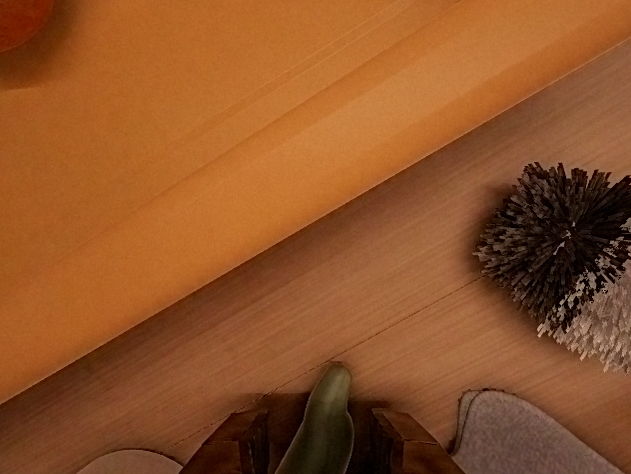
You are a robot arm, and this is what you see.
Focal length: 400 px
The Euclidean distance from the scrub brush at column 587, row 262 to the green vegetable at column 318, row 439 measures 122 millimetres.
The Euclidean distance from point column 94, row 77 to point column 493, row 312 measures 207 millimetres.
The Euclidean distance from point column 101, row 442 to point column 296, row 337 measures 119 millimetres.
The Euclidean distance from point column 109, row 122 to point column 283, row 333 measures 125 millimetres.
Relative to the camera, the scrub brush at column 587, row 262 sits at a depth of 133 millimetres.
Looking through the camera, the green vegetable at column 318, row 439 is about 165 millimetres away.
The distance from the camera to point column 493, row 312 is 176 millimetres.
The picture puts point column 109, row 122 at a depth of 180 millimetres.
